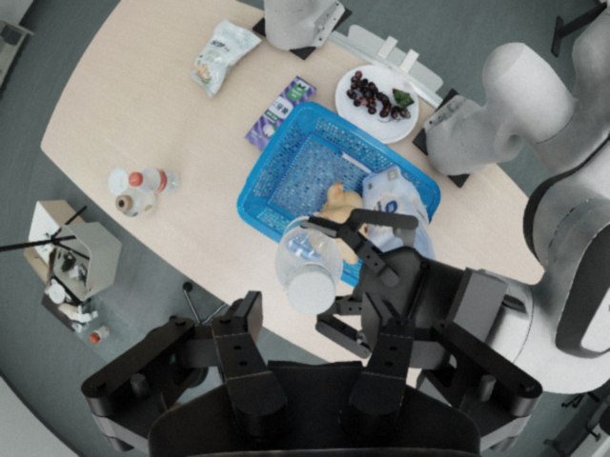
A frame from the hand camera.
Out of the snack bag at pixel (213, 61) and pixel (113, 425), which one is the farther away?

the snack bag at pixel (213, 61)

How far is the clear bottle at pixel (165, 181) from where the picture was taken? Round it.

about 54 cm

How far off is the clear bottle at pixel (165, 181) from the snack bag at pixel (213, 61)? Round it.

about 31 cm

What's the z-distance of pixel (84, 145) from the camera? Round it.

about 61 cm

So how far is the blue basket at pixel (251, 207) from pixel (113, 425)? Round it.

about 52 cm

